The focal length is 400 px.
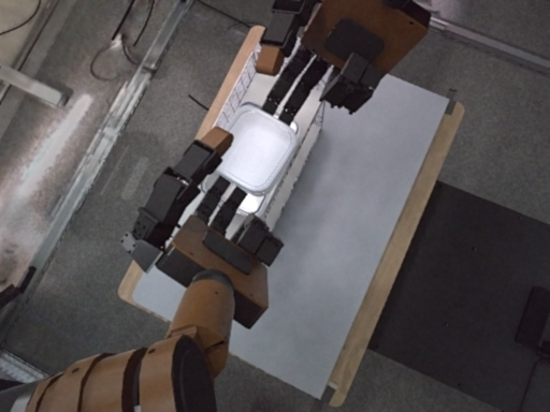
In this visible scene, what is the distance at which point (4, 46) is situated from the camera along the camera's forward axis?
1.826 m

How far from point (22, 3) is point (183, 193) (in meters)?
2.040

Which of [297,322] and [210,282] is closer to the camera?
[210,282]

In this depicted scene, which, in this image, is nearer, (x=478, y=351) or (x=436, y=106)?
(x=436, y=106)

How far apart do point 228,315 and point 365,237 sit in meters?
0.653

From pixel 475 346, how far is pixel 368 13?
0.984 metres

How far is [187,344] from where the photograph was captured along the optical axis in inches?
10.47

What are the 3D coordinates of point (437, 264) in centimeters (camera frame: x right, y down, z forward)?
(47.0, 16.9, 114.0)

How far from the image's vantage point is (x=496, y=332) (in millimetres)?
1100

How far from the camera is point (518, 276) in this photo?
112.0 cm

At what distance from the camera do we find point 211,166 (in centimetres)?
43.7

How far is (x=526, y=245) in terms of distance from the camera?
44.61 inches

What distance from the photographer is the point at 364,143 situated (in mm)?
977

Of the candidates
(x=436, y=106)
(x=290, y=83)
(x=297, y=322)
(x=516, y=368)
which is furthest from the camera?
(x=516, y=368)

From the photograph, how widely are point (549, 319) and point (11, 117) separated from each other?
2.155 m

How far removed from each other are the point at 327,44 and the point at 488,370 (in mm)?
1011

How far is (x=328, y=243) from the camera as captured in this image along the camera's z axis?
0.942 m

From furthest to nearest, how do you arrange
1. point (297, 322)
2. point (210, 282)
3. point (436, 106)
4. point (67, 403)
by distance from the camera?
1. point (436, 106)
2. point (297, 322)
3. point (210, 282)
4. point (67, 403)

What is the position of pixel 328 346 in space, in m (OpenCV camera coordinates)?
(0.121, 0.320, 0.902)

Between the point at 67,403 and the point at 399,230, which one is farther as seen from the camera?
the point at 399,230

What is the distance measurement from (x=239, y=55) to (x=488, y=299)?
3.177ft

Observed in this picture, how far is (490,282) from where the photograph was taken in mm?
1122

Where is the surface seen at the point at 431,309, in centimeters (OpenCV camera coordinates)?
(44.3, 29.4, 112.1)
